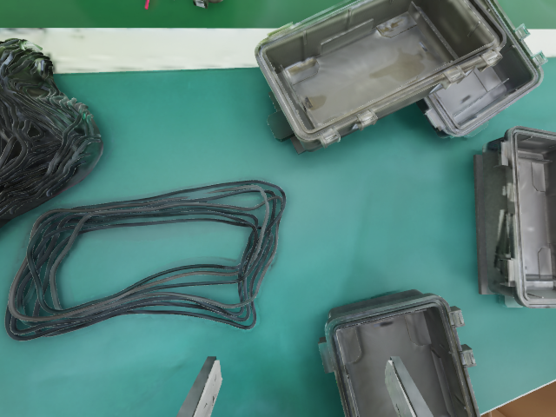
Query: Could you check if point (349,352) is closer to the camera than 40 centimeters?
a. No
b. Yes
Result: b.
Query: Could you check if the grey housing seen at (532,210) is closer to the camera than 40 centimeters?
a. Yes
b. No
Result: a.
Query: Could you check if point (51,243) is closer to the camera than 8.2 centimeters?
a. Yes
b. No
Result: b.
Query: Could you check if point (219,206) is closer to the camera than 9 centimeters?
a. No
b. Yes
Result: a.
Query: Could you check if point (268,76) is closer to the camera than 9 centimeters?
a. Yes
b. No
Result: b.
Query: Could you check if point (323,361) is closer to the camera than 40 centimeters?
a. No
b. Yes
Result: b.
